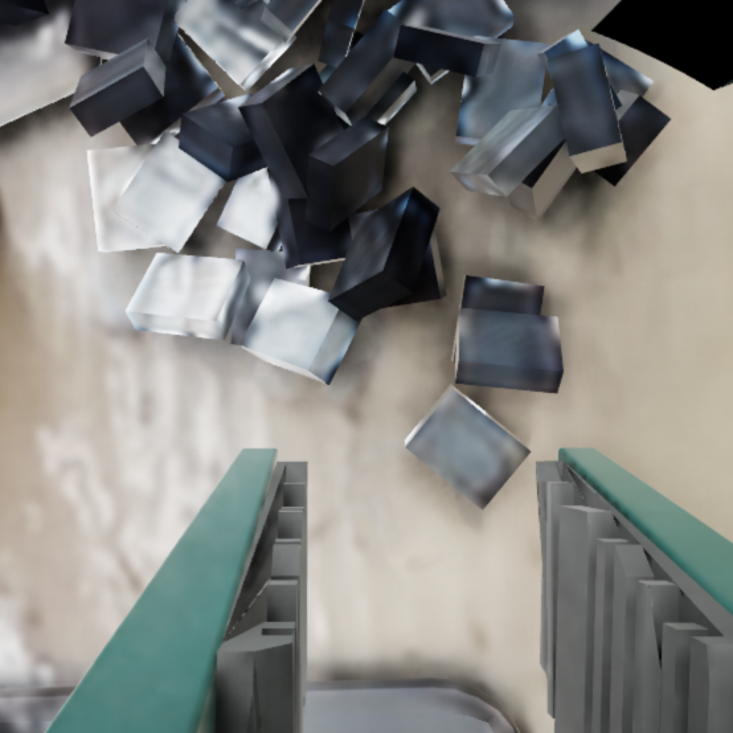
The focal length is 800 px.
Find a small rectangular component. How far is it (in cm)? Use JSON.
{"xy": [473, 445], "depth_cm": 10.5}
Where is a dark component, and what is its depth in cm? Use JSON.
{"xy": [590, 110], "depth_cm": 7.5}
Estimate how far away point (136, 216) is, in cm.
10.5
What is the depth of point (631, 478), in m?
0.077
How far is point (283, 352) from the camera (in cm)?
9.8
